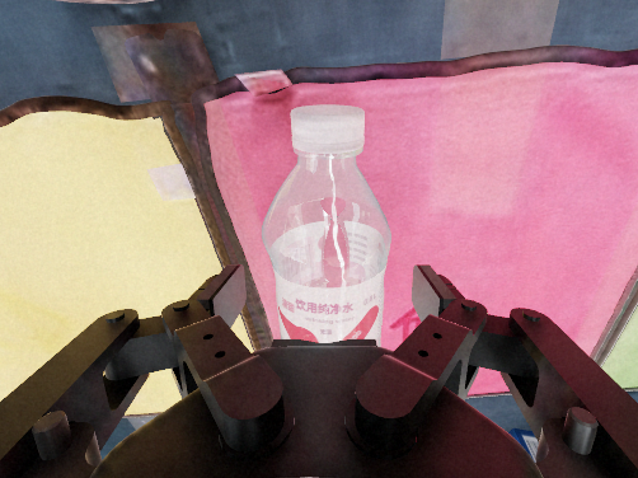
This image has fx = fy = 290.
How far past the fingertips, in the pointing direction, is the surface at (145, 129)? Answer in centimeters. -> The surface at (145, 129) is 2.8cm ahead.
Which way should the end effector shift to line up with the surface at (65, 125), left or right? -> I'm going with left.
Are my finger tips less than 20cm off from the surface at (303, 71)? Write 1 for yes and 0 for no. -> 1
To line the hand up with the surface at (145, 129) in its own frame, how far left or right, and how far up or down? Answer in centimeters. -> Shift 10.2cm to the left and 7.6cm up.
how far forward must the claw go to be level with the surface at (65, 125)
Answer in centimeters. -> About 2.8cm, forward only.
